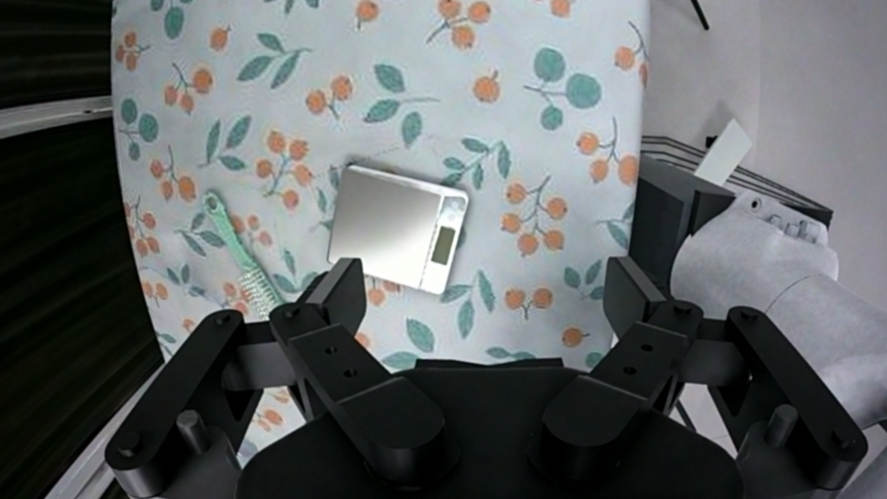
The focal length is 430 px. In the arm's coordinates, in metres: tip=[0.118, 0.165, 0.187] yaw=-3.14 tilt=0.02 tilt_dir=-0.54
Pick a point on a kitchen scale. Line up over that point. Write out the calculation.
Kitchen scale: at (417, 230)
Where the gripper would land: (484, 165)
Offset right in the image ≈ -0.062 m
Offset up in the image ≈ -0.057 m
Image right, in the arm's axes = (cos(yaw), sin(yaw)) = (cos(-3.14), sin(-3.14)) = (-1.000, -0.002)
Image up, in the arm's axes = (-sin(yaw), cos(yaw)) = (0.002, -1.000)
Move = offset right · image right + offset up · image up = -0.062 · (-1.000, -0.002) + (-0.057) · (0.002, -1.000) = (0.062, 0.057) m
New position = tip + move = (0.118, 0.165) + (0.062, 0.057) = (0.180, 0.222) m
Length of the move = √(0.062² + 0.057²) = 0.084 m
Lined up already (within 0.02 m)? 0.084 ≥ 0.02, so no
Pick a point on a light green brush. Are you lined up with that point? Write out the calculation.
Light green brush: at (227, 233)
Where the gripper would land: (484, 165)
Offset right in the image ≈ -0.279 m
Offset up in the image ≈ -0.067 m
Image right, in the arm's axes = (cos(yaw), sin(yaw)) = (cos(-3.14), sin(-3.14)) = (-1.000, -0.002)
Image up, in the arm's axes = (-sin(yaw), cos(yaw)) = (0.002, -1.000)
Move = offset right · image right + offset up · image up = -0.279 · (-1.000, -0.002) + (-0.067) · (0.002, -1.000) = (0.279, 0.068) m
New position = tip + move = (0.118, 0.165) + (0.279, 0.068) = (0.397, 0.233) m
Length of the move = √(0.279² + 0.068²) = 0.287 m
Lined up (within 0.02 m)? 0.287 ≥ 0.02, so no
